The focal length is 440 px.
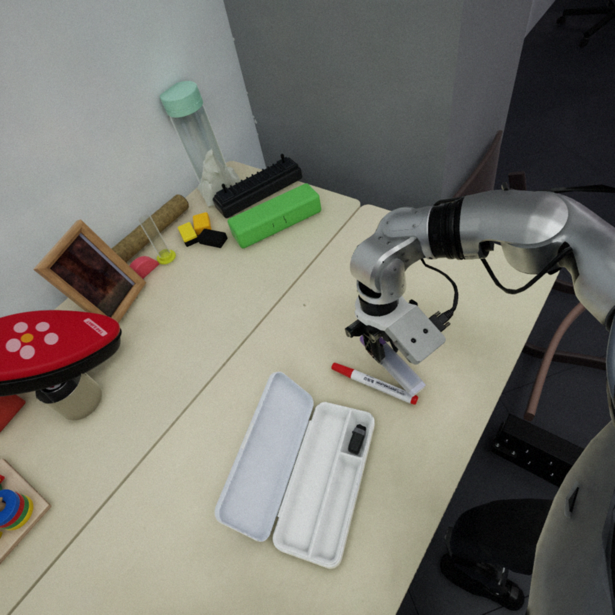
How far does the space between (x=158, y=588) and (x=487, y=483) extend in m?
1.027

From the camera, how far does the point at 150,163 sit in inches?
36.53

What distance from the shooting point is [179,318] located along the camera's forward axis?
0.807 m

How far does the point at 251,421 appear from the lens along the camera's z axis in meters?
0.562

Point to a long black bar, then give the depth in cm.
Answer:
(275, 182), 97.0 cm

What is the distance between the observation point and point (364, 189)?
1.076 metres

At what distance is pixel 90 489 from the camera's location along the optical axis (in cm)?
63.3

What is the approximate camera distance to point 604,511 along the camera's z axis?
0.885ft

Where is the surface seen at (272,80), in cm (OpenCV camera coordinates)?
(-7.8, -51.4, 99.8)

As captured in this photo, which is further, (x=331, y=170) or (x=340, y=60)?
(x=331, y=170)

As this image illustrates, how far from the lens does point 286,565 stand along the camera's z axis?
1.763ft

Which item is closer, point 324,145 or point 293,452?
point 293,452

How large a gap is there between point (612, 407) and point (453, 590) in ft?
4.028

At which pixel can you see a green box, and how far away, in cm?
[261, 216], 87.7 cm

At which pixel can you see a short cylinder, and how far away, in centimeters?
[82,403], 68.3 centimeters

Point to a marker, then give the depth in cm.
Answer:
(396, 363), 63.3 cm

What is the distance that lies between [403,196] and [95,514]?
85.4cm

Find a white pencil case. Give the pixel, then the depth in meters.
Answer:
(260, 472), 0.563 meters

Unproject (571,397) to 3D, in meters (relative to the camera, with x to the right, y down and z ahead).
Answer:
(0.832, 0.285, 1.387)

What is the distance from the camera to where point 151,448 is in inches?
26.00

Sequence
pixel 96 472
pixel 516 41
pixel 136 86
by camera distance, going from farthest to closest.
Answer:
1. pixel 516 41
2. pixel 136 86
3. pixel 96 472

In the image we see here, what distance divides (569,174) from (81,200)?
2.049 meters
